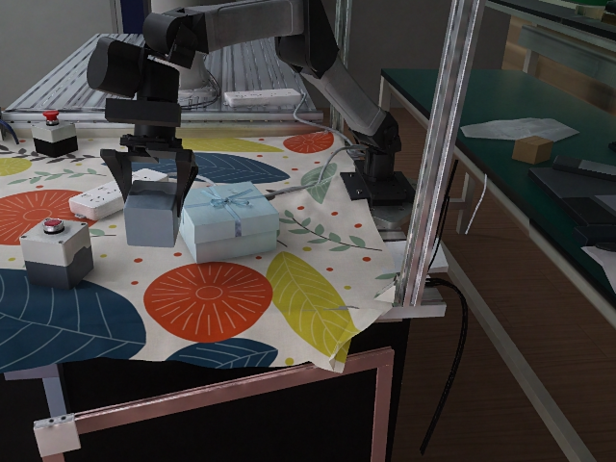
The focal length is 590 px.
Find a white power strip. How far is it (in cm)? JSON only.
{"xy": [99, 202], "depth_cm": 111.8}
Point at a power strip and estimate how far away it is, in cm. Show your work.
Location: (273, 95)
Opposite edges: (224, 100), (301, 96)
Span in the image = √((301 − 224)² + (100 − 96)²) = 77 px
Real span ≈ 21.1 cm
Distance = focal length × real span ÷ span in the image = 590 × 21.1 ÷ 77 = 161.7 cm
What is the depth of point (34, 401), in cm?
94.9
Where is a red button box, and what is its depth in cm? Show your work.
Location: (45, 141)
Opposite edges: (49, 110), (59, 156)
Span in the image = √((59 − 49)² + (156 − 110)²) = 47 px
Real span ≈ 10.9 cm
Distance = focal length × real span ÷ span in the image = 590 × 10.9 ÷ 47 = 136.8 cm
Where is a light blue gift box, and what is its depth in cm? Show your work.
Location: (231, 245)
Opposite edges: (184, 241), (270, 250)
Span in the image = √((270 − 184)² + (250 − 241)²) = 86 px
Real span ≈ 15.1 cm
Distance = focal length × real span ÷ span in the image = 590 × 15.1 ÷ 86 = 103.6 cm
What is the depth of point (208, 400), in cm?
83.4
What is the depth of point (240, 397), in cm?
85.0
